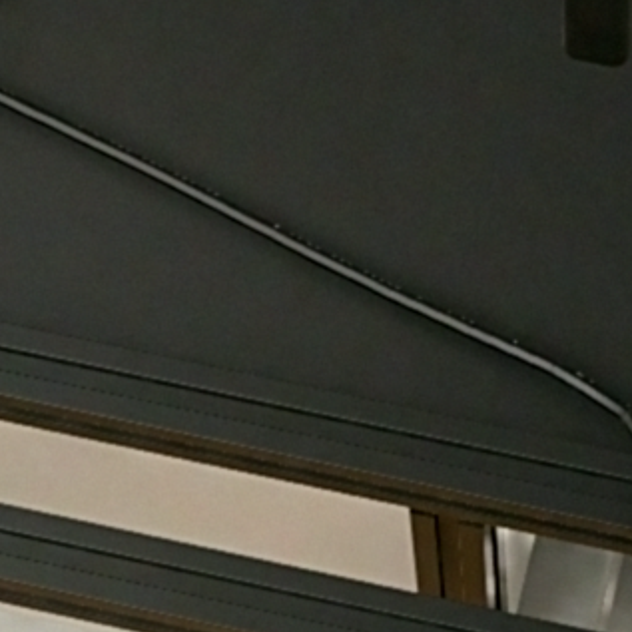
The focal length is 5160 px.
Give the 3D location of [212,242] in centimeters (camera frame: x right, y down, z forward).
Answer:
(-4.1, -2.9, 201.8)

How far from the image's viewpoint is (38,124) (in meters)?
2.041

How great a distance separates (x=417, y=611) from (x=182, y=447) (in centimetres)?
11.9

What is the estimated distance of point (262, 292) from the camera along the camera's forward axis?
2009 millimetres

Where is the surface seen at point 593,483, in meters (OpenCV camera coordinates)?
(0.105, 0.063, 1.951)

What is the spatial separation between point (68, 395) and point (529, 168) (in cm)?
20.6

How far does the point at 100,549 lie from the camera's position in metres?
1.947

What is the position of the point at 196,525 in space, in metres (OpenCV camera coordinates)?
(-0.054, 0.094, 2.326)

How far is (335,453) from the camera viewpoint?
6.418ft

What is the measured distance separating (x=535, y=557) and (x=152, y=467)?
31.3cm

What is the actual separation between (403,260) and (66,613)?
0.193 metres

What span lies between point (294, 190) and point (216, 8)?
0.281 ft

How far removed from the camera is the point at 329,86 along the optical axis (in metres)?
2.041

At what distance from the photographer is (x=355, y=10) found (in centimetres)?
205.3

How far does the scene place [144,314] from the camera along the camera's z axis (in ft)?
6.588

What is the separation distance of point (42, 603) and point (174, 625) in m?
0.054

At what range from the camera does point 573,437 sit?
1.979 metres

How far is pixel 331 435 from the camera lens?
1.964 metres
